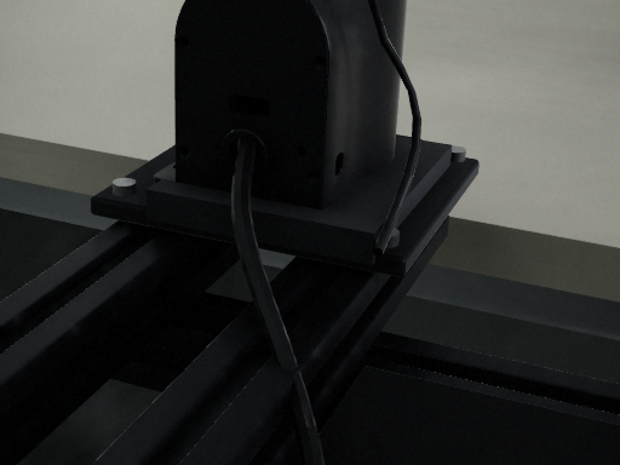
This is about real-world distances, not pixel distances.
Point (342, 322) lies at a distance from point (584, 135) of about 11 inches.
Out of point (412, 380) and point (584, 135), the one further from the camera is point (584, 135).
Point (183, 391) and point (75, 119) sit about 12 inches from each other.
